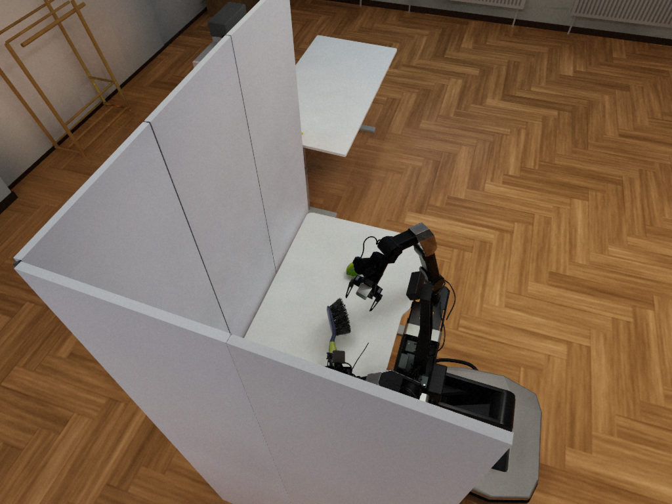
For the brush near 340,309 versus the spot at pixel 628,411, closer to the camera is the brush near 340,309.
Relative to the camera, the spot at pixel 494,348 sits at a depth of 2.6 m.
In terms of distance to the camera, between the spot at pixel 324,344 and the spot at pixel 617,330 the larger belongs to the spot at pixel 617,330.
Of the spot at pixel 230,64 and the spot at pixel 352,252, the shallower in depth is the spot at pixel 230,64.
In camera coordinates, the spot at pixel 245,352 has a depth of 0.7 m.
A straight line from the spot at pixel 352,252 to the brush near 340,309 would be 0.4 m long.
The straight-line distance between the spot at pixel 494,348 and the spot at pixel 230,64 is 2.0 m.
The distance from the spot at pixel 617,330 to the spot at pixel 245,352 is 2.6 m.
